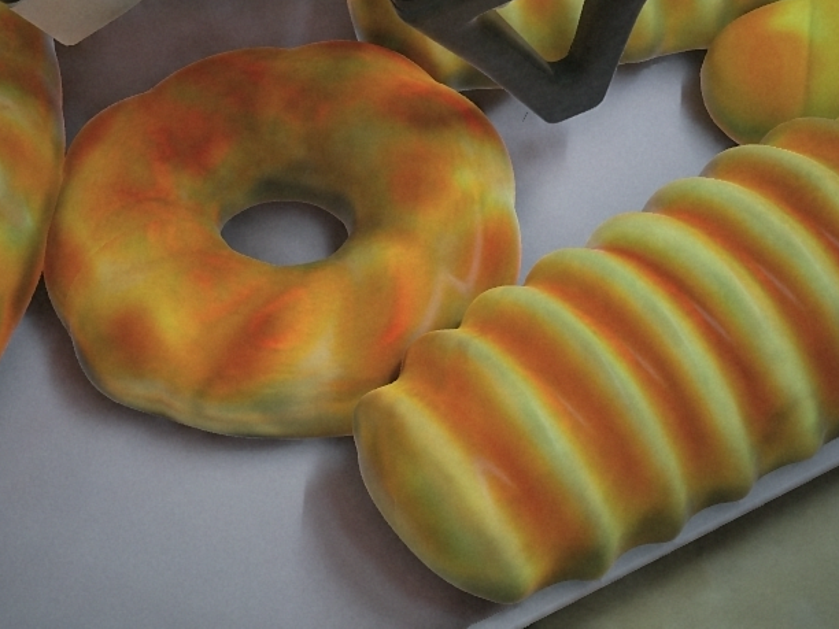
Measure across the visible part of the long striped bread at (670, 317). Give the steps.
Actual size ≈ 6.2 cm
Endpoints: (611, 216), (764, 475)
Apparent size = √((764 - 611)² + (475 - 216)²) = 301 px
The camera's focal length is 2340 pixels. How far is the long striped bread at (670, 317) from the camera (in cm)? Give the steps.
Depth = focal length × actual size / apparent size = 2340 × 6.2 / 301 = 48.2 cm
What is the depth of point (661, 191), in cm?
49.7
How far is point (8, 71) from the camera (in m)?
0.521
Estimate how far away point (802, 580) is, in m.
0.469
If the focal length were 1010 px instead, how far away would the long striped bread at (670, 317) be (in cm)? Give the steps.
Depth = focal length × actual size / apparent size = 1010 × 6.2 / 301 = 20.8 cm
